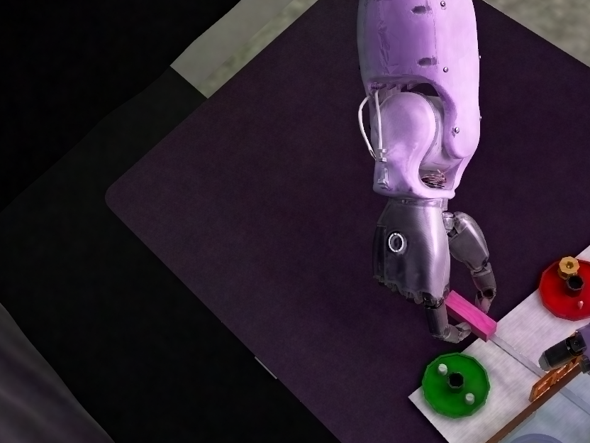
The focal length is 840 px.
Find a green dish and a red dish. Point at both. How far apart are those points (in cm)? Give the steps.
Green dish: at (449, 385), depth ≈ 94.4 cm
Red dish: at (571, 294), depth ≈ 96.7 cm
Difference across the image ≈ 17.7 cm
Depth difference = 96.7 − 94.4 = 2.3 cm
Distance = √(difference across the image² + depth difference²) = √(17.7² + 2.3²) = 17.8 cm
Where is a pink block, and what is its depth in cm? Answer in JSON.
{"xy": [470, 313], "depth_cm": 93.4}
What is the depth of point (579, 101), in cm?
107.5
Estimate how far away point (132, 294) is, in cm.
192.6
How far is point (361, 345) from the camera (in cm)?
101.6
